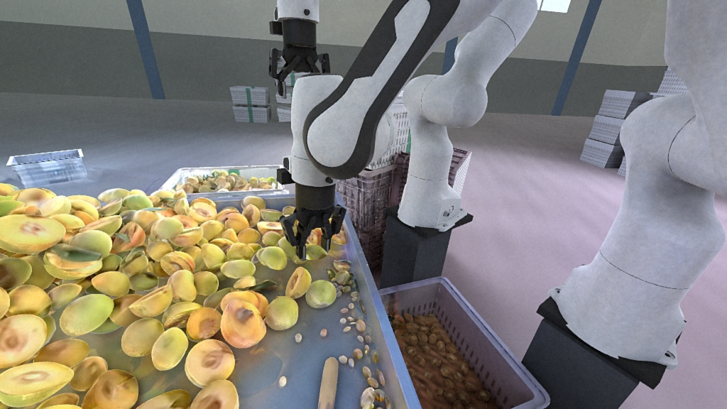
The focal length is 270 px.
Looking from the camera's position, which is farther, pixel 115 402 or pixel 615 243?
pixel 615 243

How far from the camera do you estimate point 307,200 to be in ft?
1.598

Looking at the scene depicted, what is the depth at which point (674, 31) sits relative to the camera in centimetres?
30.9

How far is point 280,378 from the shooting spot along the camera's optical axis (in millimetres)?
388

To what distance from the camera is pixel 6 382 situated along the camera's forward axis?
285 millimetres

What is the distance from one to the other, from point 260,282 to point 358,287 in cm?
20.3

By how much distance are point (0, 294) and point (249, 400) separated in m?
0.337

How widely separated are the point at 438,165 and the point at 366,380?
50.2 cm

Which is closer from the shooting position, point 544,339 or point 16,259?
point 16,259

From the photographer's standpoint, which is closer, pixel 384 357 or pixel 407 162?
pixel 384 357

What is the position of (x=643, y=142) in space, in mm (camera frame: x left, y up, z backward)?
(-405, 90, -394)

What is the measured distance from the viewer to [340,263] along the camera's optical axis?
0.605 metres

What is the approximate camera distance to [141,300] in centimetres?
40.9

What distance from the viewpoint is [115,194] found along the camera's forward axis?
633 mm

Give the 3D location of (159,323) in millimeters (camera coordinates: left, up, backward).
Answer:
(304, -177, -406)

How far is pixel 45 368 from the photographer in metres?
0.317

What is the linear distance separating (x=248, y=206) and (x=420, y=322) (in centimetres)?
57.5
